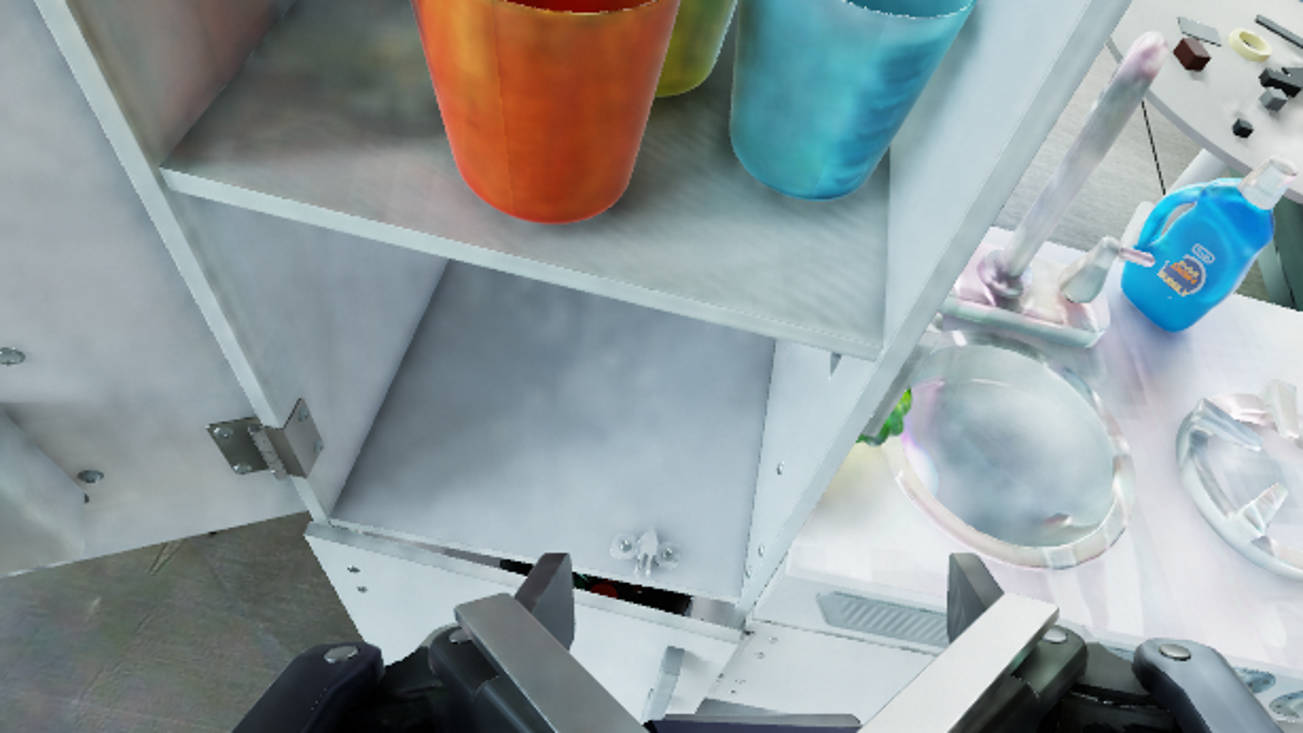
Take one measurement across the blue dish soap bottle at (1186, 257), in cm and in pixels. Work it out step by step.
Real size ~ 9.9 cm
Edges: (1137, 310), (1243, 196)
Apparent size = sqrt((1243 - 1137)**2 + (310 - 196)**2) = 156 px
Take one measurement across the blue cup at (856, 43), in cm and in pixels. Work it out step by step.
Real size ~ 6.9 cm
Edges: (737, 32), (946, 52)
Apparent size = sqrt((946 - 737)**2 + (52 - 32)**2) = 210 px
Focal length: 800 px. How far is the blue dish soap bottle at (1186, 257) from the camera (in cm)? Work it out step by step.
Distance from the camera = focal length * real size / apparent size = 800 * 9.9 / 156 = 50.8 cm
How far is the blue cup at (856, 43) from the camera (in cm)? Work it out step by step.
Distance from the camera = focal length * real size / apparent size = 800 * 6.9 / 210 = 26.3 cm
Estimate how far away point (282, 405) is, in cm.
36.2
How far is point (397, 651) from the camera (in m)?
0.605
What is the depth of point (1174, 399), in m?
0.534
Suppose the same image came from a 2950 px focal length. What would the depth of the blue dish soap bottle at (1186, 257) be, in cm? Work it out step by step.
Distance from the camera = focal length * real size / apparent size = 2950 * 9.9 / 156 = 187.2 cm
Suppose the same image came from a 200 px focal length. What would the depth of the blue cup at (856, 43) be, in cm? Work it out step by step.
Distance from the camera = focal length * real size / apparent size = 200 * 6.9 / 210 = 6.6 cm
